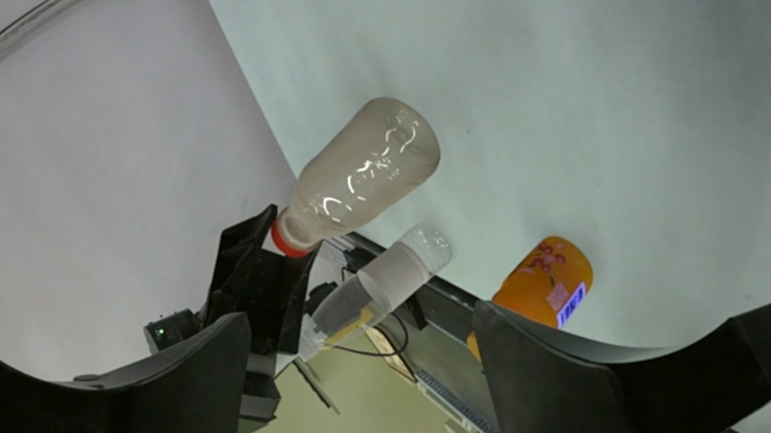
> How far apart are the fingertips and the spot at (691, 176) in inches?
About 8.4 inches
> To center the gripper on the spot at (469, 54), go left or right?
Right
> Along the direction of approach, how far does the translucent bottle at pixel (357, 154) lie ahead of the tips in inches?
About 3.9 inches
> What is the fingertip distance to the spot at (705, 66) in inches?
About 8.4 inches
